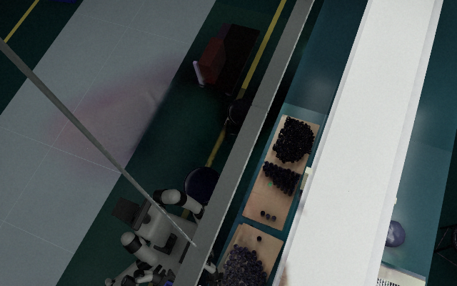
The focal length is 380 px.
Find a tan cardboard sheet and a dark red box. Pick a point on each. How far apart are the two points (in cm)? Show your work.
Tan cardboard sheet: at (272, 202), depth ≈ 256.0 cm
Dark red box: at (211, 65), depth ≈ 342.6 cm
Offset across the image ≈ 119.8 cm
Depth offset = 342.6 − 256.0 = 86.6 cm
Distance = √(offset across the image² + depth offset²) = √(119.8² + 86.6²) = 147.8 cm
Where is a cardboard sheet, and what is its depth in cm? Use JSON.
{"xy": [273, 159], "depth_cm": 269.3}
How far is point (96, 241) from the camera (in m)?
3.308
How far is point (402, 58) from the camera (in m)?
2.540
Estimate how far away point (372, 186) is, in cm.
219.0
